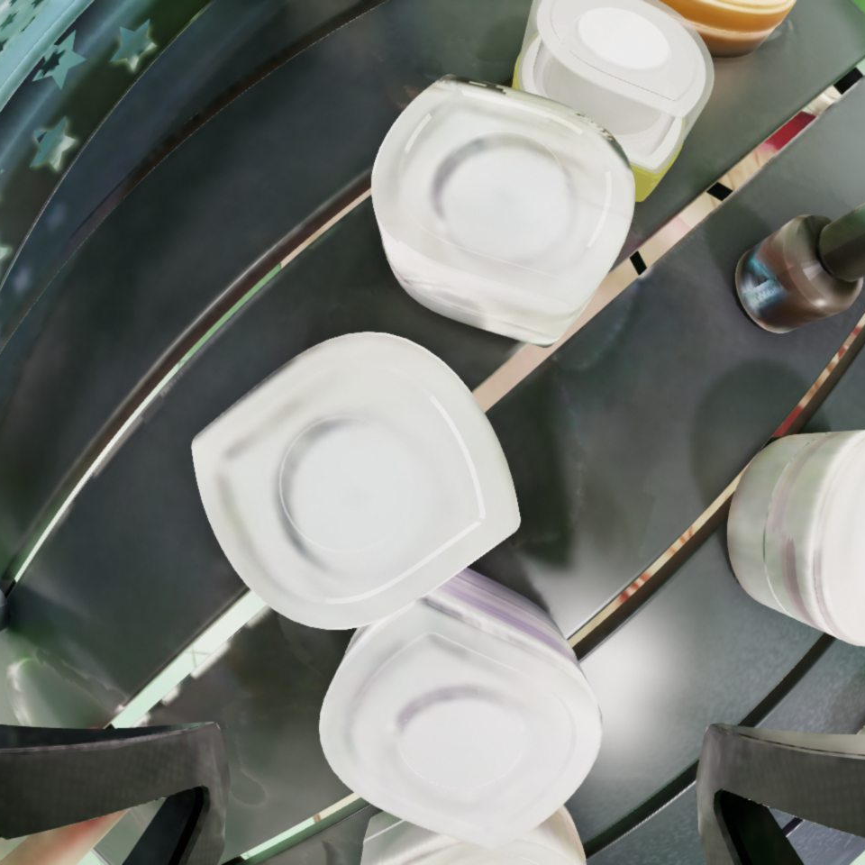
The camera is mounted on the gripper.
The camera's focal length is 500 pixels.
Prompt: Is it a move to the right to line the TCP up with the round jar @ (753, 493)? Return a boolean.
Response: True

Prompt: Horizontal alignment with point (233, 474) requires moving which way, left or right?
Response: left

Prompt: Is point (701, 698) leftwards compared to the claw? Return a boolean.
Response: False

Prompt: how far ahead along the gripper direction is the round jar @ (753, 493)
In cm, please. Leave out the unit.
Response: 4.4

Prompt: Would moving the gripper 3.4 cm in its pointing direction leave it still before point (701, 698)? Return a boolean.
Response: True

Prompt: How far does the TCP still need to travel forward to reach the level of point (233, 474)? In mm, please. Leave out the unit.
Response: 17

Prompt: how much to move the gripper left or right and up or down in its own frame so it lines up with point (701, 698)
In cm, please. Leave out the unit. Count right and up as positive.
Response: [6.9, -2.0]

